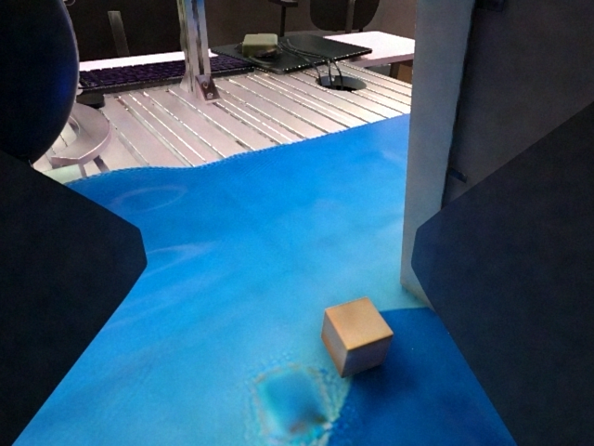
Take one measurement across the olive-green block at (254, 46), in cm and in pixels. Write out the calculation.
Real size ≈ 9.8 cm
Endpoints: (235, 46), (280, 46)
Size in the image = 280 − 235 = 45 px
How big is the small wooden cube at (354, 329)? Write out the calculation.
Real size ≈ 4.2 cm
Endpoints: (341, 303), (372, 366)
Size in the image = √((372 − 341)² + (366 − 303)²) = 70 px
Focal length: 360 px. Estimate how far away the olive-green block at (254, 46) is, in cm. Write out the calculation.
Depth = focal length × real size / size in the image = 360 × 9.8 / 45 = 78.4 cm
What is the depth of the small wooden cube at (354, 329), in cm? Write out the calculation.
Depth = focal length × real size / size in the image = 360 × 4.2 / 70 = 21.6 cm
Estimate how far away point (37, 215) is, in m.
0.06
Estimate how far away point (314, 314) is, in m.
0.24
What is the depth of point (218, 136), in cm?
47.7
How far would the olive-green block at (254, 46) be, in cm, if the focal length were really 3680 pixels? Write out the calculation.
Depth = focal length × real size / size in the image = 3680 × 9.8 / 45 = 801.4 cm
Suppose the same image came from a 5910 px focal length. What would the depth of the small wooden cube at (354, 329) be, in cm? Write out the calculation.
Depth = focal length × real size / size in the image = 5910 × 4.2 / 70 = 354.6 cm
